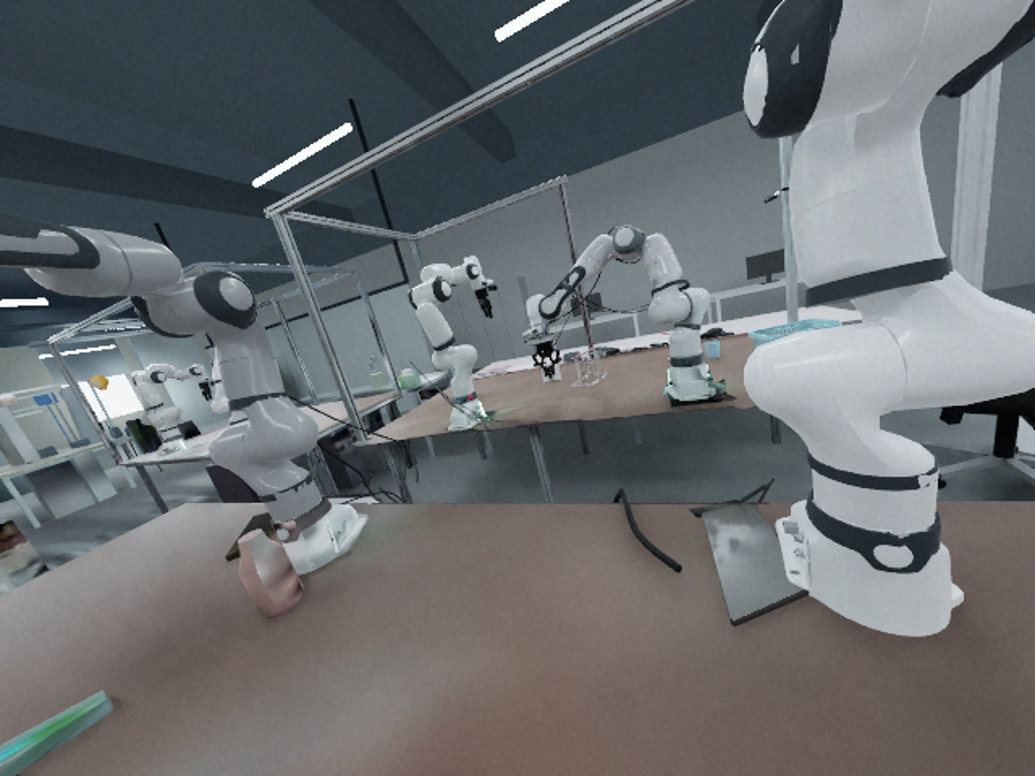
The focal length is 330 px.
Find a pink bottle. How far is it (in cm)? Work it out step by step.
Pixel: (275, 597)
Opposite edges: (247, 533), (286, 611)
Size in the image = sqrt((286 - 247)^2 + (611 - 533)^2) = 87 px
Physical size ≈ 18.7 cm
Depth = focal length * physical size / size in the image = 330 * 18.7 / 87 = 70.9 cm
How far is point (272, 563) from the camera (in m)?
0.691
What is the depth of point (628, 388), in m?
1.602
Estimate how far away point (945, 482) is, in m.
1.503
